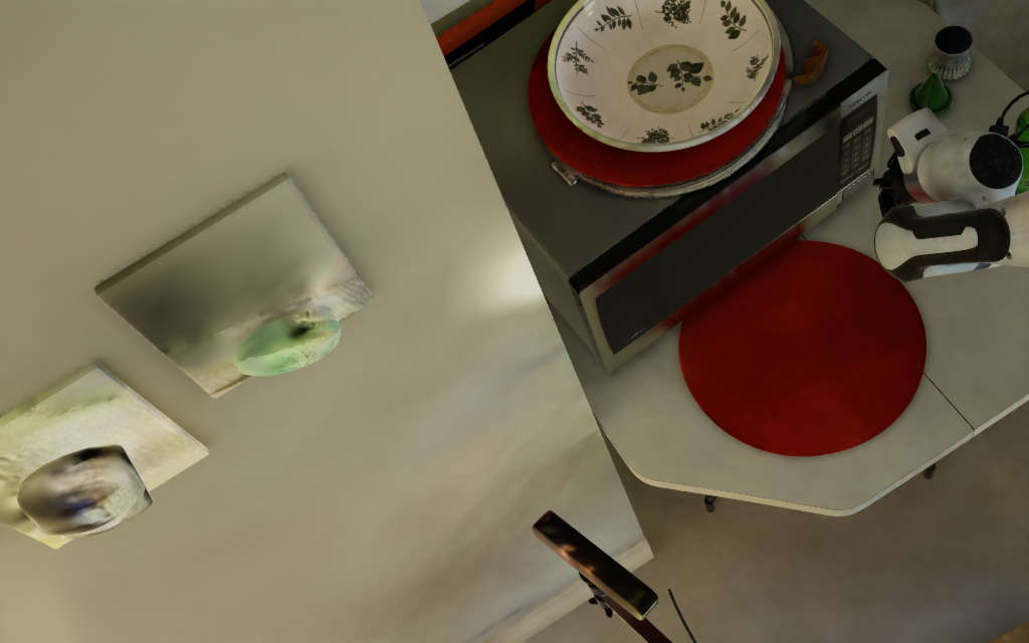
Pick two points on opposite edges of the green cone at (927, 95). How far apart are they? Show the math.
Physical size ~ 6.5 cm
Edge pixels: (919, 84), (942, 115)
Apparent size = sqrt((942 - 919)**2 + (115 - 84)**2) = 39 px
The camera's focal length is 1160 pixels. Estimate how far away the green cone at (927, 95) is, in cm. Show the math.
Distance = focal length * physical size / apparent size = 1160 * 6.5 / 39 = 193.3 cm
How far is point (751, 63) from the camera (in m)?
1.655
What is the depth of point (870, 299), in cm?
181.5
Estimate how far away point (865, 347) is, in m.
1.782
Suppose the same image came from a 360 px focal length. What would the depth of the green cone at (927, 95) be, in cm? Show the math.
Distance = focal length * physical size / apparent size = 360 * 6.5 / 39 = 60.0 cm
